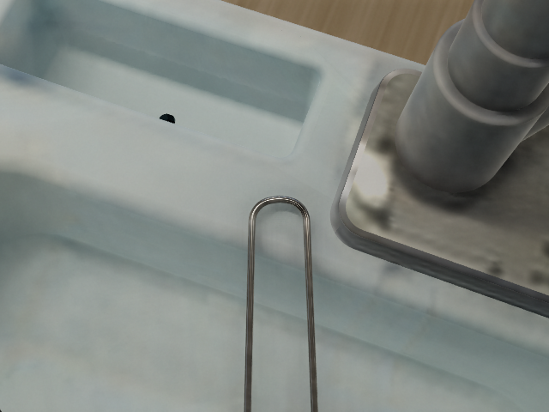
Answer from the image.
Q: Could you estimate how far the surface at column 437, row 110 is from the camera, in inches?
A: 6.1
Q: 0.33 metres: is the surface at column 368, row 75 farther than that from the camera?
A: no
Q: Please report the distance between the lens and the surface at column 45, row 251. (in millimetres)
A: 240
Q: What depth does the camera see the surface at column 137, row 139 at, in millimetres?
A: 194
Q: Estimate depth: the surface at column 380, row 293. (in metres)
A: 0.184
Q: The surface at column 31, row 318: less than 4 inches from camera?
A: no
